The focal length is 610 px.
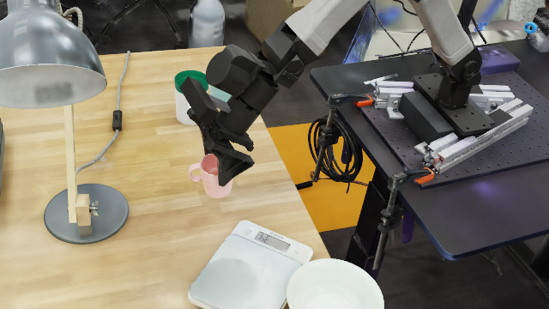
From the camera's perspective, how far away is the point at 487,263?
2.107m

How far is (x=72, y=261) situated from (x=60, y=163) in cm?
25.7

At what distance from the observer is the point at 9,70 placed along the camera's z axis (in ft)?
2.547

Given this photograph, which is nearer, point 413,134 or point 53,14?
point 53,14

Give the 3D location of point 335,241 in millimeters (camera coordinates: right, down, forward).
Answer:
(212, 301, 2108)

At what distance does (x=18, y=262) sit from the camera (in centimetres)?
102.5

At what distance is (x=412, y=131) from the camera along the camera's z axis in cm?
128.7

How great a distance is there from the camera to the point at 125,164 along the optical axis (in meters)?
1.236

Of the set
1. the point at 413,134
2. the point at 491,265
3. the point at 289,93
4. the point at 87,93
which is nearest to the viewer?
the point at 87,93

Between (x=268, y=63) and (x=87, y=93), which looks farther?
(x=268, y=63)

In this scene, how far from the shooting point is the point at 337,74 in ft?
4.751

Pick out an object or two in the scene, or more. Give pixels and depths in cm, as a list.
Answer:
- lamp cord switch [116,119]: 131.1 cm
- pink cup [211,190]: 109.9 cm
- desk lamp [42,50]: 66.7 cm

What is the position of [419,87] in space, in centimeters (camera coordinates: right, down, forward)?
(30.9, -14.4, 130.4)

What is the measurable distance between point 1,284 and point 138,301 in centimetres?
22.4

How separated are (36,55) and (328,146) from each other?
83.8 centimetres

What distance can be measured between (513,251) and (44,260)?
5.326 ft

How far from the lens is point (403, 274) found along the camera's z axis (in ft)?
6.657

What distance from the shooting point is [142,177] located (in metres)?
1.213
